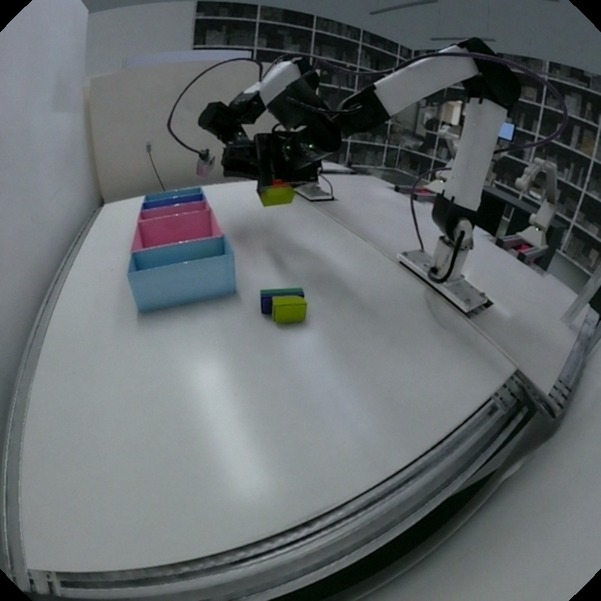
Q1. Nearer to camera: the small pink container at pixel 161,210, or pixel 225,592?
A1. pixel 225,592

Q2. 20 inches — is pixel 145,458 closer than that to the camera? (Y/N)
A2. Y

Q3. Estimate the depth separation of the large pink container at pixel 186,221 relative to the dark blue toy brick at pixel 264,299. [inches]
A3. 6 inches

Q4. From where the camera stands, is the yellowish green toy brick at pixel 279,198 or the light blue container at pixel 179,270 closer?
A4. the light blue container

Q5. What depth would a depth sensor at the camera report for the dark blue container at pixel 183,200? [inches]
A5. 26 inches

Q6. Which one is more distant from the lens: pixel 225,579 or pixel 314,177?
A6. pixel 314,177

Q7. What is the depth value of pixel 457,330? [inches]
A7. 16 inches

